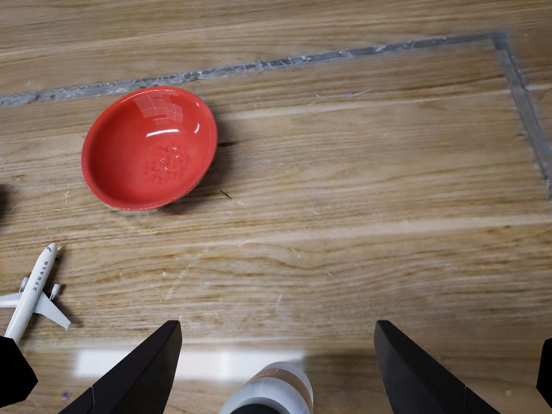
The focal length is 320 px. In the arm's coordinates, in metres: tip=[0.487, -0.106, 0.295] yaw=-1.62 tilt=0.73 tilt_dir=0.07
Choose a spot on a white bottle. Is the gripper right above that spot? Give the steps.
White bottle: pixel (282, 385)
Spot straight below the gripper: (301, 327)
Gap right in the picture ≈ -0.008 m
Gap up in the picture ≈ -0.034 m
Picture right, in the arm's axes = (cos(yaw), sin(yaw)) = (cos(-1.62), sin(-1.62)) = (-0.049, -0.999)
Picture up, in the arm's axes = (-sin(yaw), cos(yaw)) = (0.999, -0.049)
Move = gap right × picture right + gap up × picture up = -0.008 × (-0.049, -0.999) + (-0.034) × (0.999, -0.049) = (-0.034, 0.010) m
Target = tip + move = (0.487, -0.106) + (-0.034, 0.010) = (0.453, -0.096) m
Length of the move = √((-0.034)² + 0.010²) = 0.035 m
Lined up (within 0.02 m)? 0.035 ≥ 0.02, so no
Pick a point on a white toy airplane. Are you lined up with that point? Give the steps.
White toy airplane: pixel (30, 287)
Spot straight below the gripper: (301, 327)
Gap right in the picture ≈ -0.305 m
Gap up in the picture ≈ 0.044 m
Picture right, in the arm's axes = (cos(yaw), sin(yaw)) = (cos(-1.62), sin(-1.62)) = (-0.049, -0.999)
Picture up, in the arm's axes = (-sin(yaw), cos(yaw)) = (0.999, -0.049)
Move = gap right × picture right + gap up × picture up = -0.305 × (-0.049, -0.999) + 0.044 × (0.999, -0.049) = (0.059, 0.303) m
Target = tip + move = (0.487, -0.106) + (0.059, 0.303) = (0.546, 0.197) m
Length of the move = √(0.059² + 0.303²) = 0.309 m
Lined up (within 0.02 m)? 0.309 ≥ 0.02, so no
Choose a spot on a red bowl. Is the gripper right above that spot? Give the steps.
Red bowl: pixel (139, 142)
Spot straight below the gripper: (301, 327)
Gap right in the picture ≈ -0.209 m
Gap up in the picture ≈ 0.232 m
Picture right, in the arm's axes = (cos(yaw), sin(yaw)) = (cos(-1.62), sin(-1.62)) = (-0.049, -0.999)
Picture up, in the arm's axes = (-sin(yaw), cos(yaw)) = (0.999, -0.049)
Move = gap right × picture right + gap up × picture up = -0.209 × (-0.049, -0.999) + 0.232 × (0.999, -0.049) = (0.242, 0.197) m
Target = tip + move = (0.487, -0.106) + (0.242, 0.197) = (0.729, 0.091) m
Length of the move = √(0.242² + 0.197²) = 0.312 m
Lined up (within 0.02 m)? 0.312 ≥ 0.02, so no
